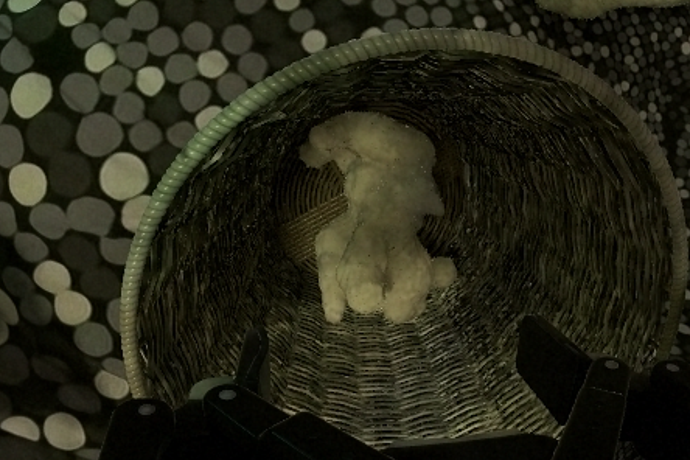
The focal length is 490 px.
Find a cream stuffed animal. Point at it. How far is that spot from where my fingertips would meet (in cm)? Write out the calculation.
Where the fingertips would meet: at (392, 332), depth ≈ 17.0 cm
Cream stuffed animal: at (372, 160), depth ≈ 37.0 cm
Ahead = object depth - fingertip depth = 37.0 - 17.0 = 20.0 cm
Right of the fingertips ≈ 2.6 cm
Down from the fingertips ≈ -10.7 cm
Distance = √(ahead² + right² + down²) = √(20.0² + 2.6² + (-10.7)²) = 22.8 cm
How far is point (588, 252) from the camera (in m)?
0.26
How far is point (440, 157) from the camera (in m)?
0.42
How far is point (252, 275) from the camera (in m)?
0.38
